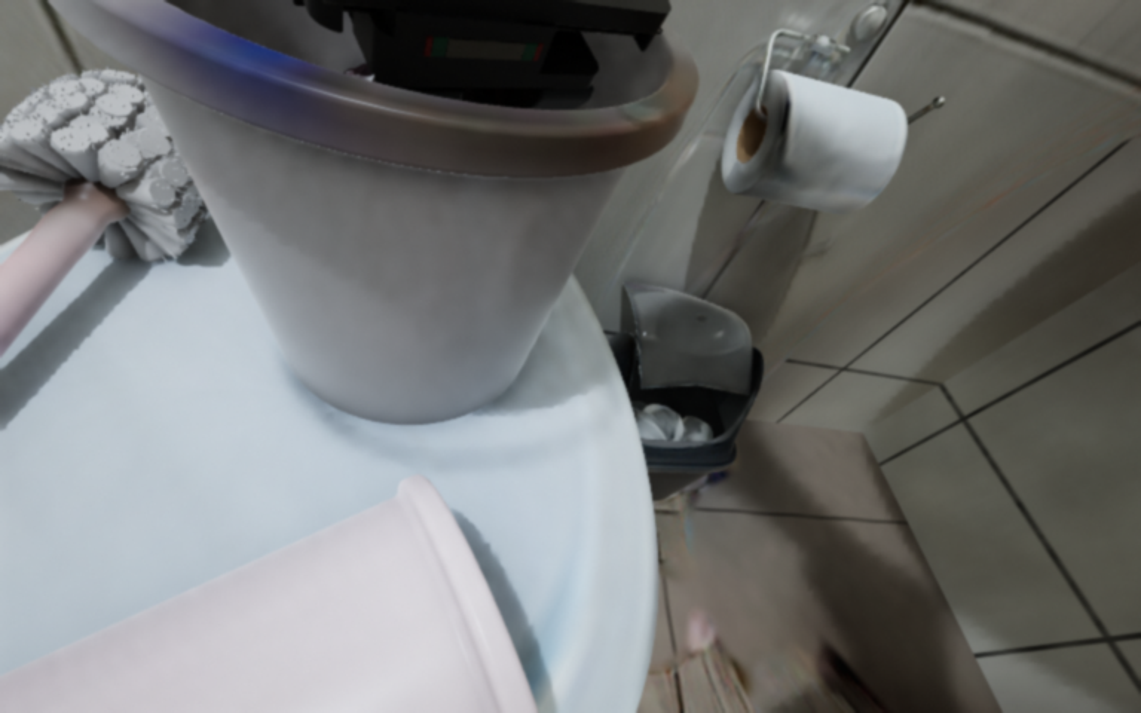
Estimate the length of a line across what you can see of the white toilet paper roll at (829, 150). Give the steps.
Physical size: about 13.4 cm
Edges: (729, 125), (897, 167)
Size in pixels = sqrt((897 - 729)^2 + (167 - 125)^2) = 173 px
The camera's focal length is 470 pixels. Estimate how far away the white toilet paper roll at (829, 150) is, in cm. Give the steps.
Depth = focal length * physical size / size in pixels = 470 * 13.4 / 173 = 36.4 cm
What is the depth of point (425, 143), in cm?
9.6
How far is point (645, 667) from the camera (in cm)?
21.1
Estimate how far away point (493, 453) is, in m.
0.238
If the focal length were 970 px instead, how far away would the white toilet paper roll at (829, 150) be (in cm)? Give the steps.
Depth = focal length * physical size / size in pixels = 970 * 13.4 / 173 = 75.1 cm
